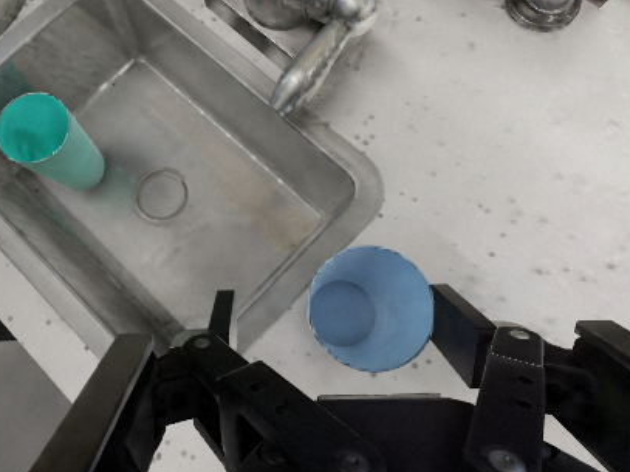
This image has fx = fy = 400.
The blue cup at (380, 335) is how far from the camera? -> About 20.3 centimeters from the camera.
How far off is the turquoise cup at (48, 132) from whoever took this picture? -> Estimated at 26.4 centimeters.
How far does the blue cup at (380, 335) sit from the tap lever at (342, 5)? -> Around 16.4 centimeters, point to point.
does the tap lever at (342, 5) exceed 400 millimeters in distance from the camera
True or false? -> False
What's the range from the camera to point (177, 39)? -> About 25.9 centimeters from the camera.
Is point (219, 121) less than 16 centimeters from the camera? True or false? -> False
